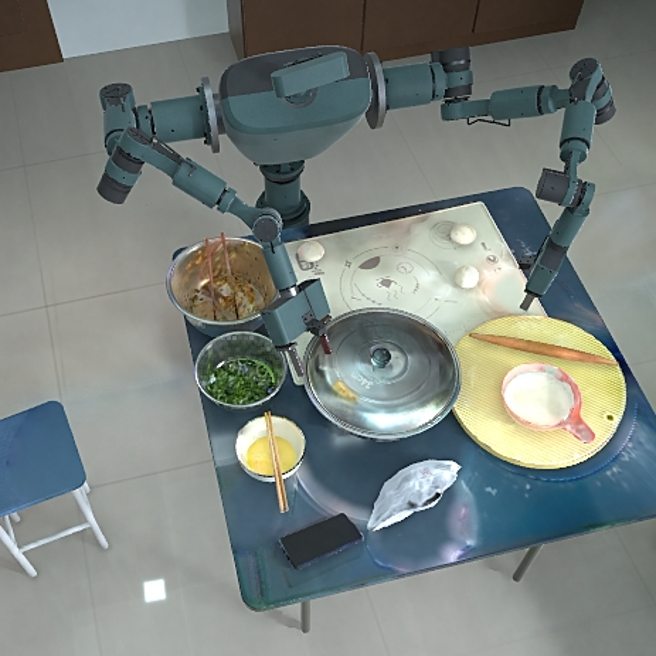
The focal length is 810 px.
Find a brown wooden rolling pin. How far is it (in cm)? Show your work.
Pixel: (530, 345)
Edges: (469, 334), (617, 364)
Apparent size = √((617 - 469)² + (364 - 334)²) = 151 px
True size ≈ 33.8 cm
Distance from the camera = focal length · true size / apparent size = 810 · 33.8 / 151 = 181.3 cm
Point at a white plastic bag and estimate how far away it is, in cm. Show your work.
Pixel: (410, 499)
Edges: (374, 507), (459, 468)
Apparent size = √((459 - 374)² + (507 - 468)²) = 94 px
True size ≈ 19.9 cm
Distance from the camera = focal length · true size / apparent size = 810 · 19.9 / 94 = 171.5 cm
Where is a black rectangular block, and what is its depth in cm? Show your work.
Pixel: (308, 553)
Edges: (285, 555), (354, 524)
Apparent size = √((354 - 285)² + (555 - 524)²) = 76 px
True size ≈ 15.7 cm
Distance from the camera = focal length · true size / apparent size = 810 · 15.7 / 76 = 167.3 cm
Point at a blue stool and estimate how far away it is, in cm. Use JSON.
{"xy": [7, 447], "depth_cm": 217.2}
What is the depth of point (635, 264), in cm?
307.2
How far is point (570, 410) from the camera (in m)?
1.764
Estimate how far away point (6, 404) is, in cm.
281.6
